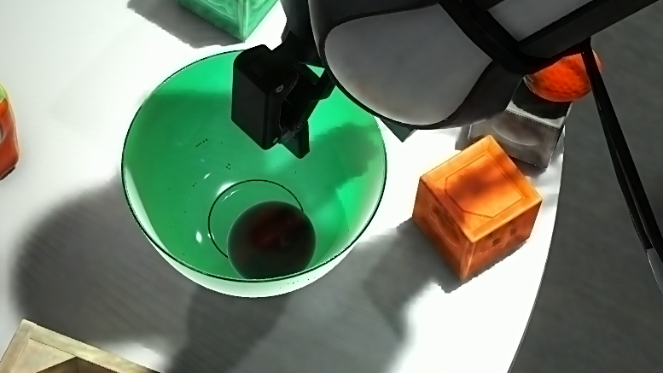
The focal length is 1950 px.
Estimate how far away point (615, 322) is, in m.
1.997
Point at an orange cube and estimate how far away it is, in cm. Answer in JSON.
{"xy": [473, 224], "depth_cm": 115.4}
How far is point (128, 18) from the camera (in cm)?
125.7
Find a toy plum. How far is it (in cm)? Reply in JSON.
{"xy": [270, 250], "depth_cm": 113.6}
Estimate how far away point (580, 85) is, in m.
1.167
